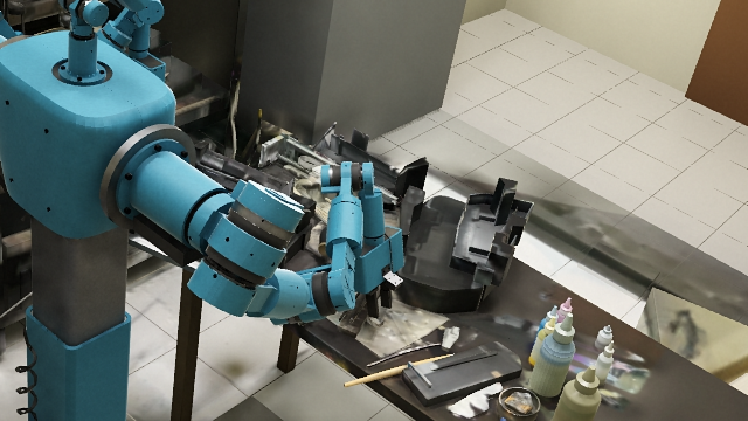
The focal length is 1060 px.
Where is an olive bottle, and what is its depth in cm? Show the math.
Position in the image: (573, 401)
Edges: (563, 389), (600, 403)
Size in pixels = sqrt((600 - 563)**2 + (403 - 389)**2) = 40 px
Actual size ~ 7.3 cm
Distance from the camera = focal length * actual size / size in pixels = 1060 * 7.3 / 40 = 193.4 cm
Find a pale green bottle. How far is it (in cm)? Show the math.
Position in the image: (545, 375)
Edges: (539, 354), (570, 365)
Size in pixels = sqrt((570 - 539)**2 + (365 - 354)**2) = 33 px
Actual size ~ 6.4 cm
Distance from the camera = focal length * actual size / size in pixels = 1060 * 6.4 / 33 = 205.6 cm
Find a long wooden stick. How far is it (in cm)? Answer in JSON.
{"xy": [374, 377], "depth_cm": 209.3}
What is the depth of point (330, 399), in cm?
305.5
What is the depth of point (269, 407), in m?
2.990
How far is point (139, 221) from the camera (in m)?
1.622
